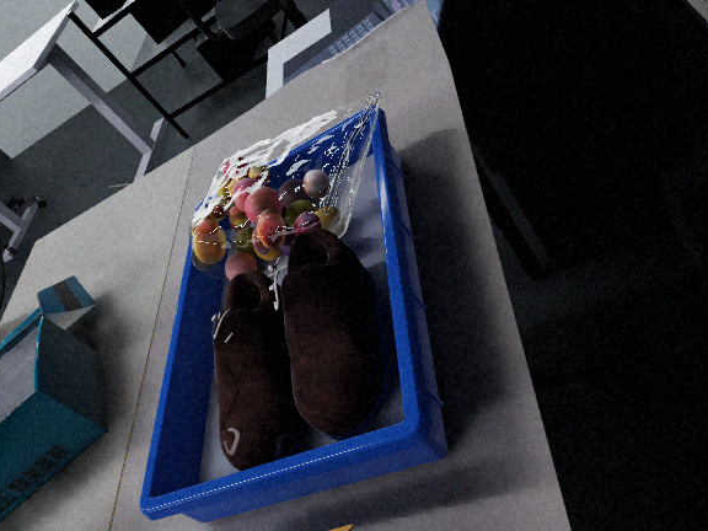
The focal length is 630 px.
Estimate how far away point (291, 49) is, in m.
1.419
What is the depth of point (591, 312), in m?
1.286
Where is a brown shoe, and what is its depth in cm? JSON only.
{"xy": [343, 359], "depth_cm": 45.4}
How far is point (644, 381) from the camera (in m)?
1.145
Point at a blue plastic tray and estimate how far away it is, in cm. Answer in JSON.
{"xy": [422, 401], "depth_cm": 39.9}
